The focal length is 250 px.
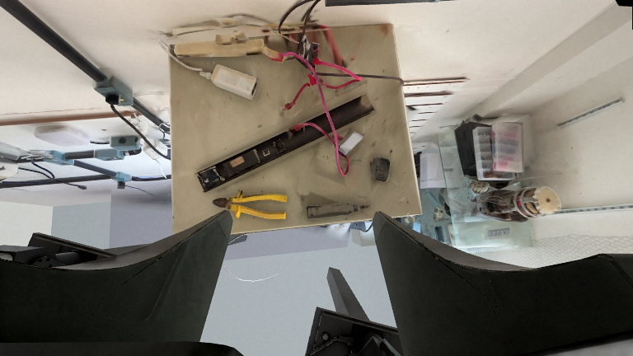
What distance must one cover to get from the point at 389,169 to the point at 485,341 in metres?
0.527

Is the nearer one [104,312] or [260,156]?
[104,312]

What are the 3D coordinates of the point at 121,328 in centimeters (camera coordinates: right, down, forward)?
(-5.1, 3.9, 6.6)

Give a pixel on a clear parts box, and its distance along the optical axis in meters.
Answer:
(499,150), 1.034 meters

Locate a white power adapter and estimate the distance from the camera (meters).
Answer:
(230, 76), 0.574 meters

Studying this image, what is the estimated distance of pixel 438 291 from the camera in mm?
84

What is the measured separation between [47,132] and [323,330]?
1.180 meters

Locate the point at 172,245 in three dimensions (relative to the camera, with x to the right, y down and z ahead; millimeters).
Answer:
(-52, 24, 91)

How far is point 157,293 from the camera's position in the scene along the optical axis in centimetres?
8.1

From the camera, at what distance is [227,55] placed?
1.986 ft

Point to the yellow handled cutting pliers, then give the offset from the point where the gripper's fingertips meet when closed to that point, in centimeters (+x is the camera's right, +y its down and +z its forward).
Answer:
(253, 212), offset (-12.6, 5.5, 39.2)

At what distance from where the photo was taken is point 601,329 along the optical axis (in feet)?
0.127

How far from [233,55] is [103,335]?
2.152 feet

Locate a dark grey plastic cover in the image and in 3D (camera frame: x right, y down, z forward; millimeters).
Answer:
(377, 168), at (139, -21, 570)

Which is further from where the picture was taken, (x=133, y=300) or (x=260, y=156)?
(x=260, y=156)

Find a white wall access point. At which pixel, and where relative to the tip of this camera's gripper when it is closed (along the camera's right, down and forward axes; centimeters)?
(53, 132), offset (-95.5, -18.5, 77.6)

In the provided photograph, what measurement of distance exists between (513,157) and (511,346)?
1.242m

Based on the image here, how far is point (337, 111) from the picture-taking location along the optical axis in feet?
1.963

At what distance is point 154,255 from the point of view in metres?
0.081

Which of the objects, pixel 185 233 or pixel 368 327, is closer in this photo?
pixel 185 233

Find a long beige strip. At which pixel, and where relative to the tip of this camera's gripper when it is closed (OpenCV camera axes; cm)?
(242, 44), offset (-16.5, -33.0, 44.5)

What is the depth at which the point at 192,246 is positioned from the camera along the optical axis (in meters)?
0.103

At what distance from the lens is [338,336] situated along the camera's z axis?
0.486 meters
